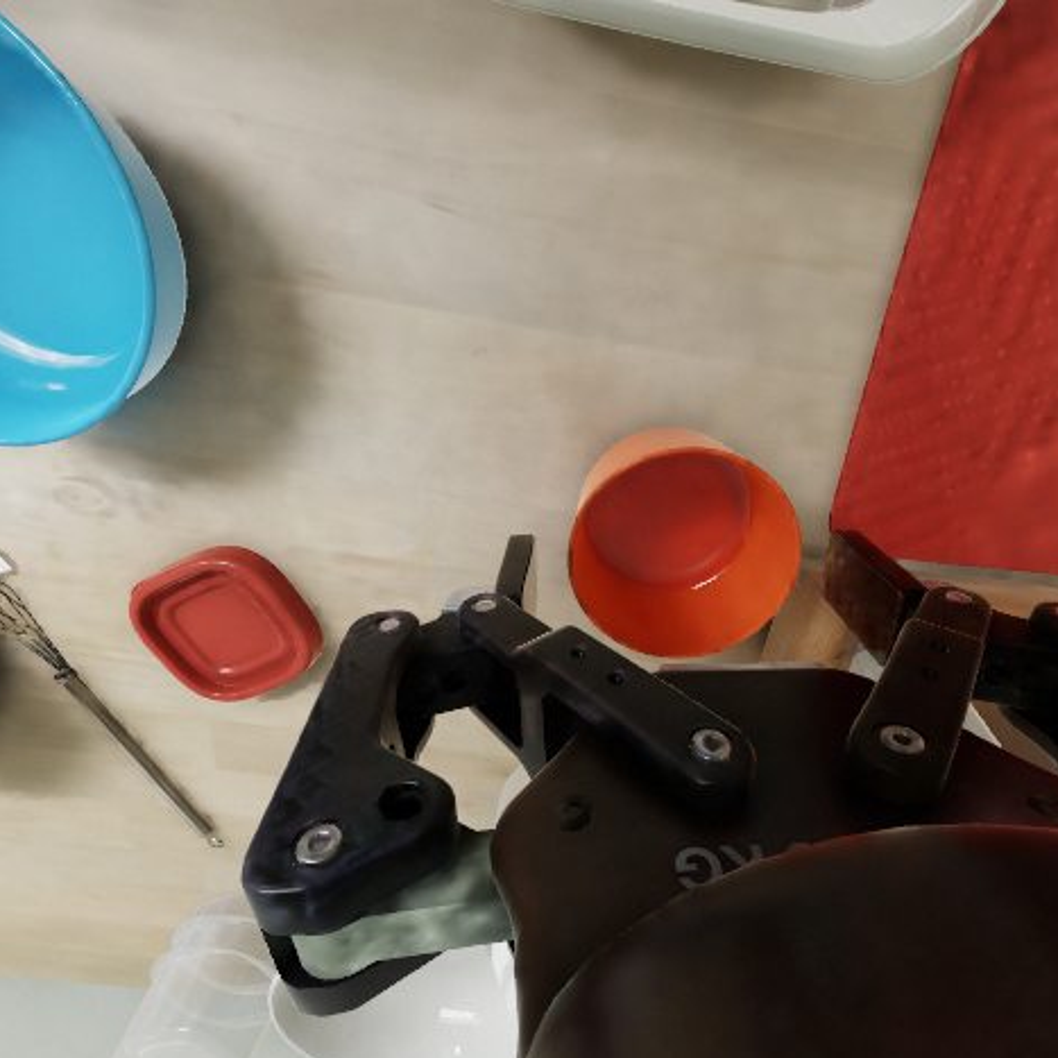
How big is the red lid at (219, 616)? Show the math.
Physical size ~ 6.7 cm
Opposite edges: (181, 558), (269, 690)
Apparent size = sqrt((269 - 181)**2 + (690 - 558)**2) = 159 px
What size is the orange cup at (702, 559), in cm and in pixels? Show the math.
Physical size ~ 7.5 cm
Opposite edges: (580, 498), (785, 601)
Apparent size = sqrt((785 - 580)**2 + (601 - 498)**2) = 229 px
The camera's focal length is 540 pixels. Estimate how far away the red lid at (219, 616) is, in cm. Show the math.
Distance = focal length * physical size / apparent size = 540 * 6.7 / 159 = 22.8 cm
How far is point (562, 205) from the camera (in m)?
0.175
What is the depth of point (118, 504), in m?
0.217
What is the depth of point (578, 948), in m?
0.055
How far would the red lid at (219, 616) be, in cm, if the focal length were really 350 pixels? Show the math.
Distance = focal length * physical size / apparent size = 350 * 6.7 / 159 = 14.7 cm
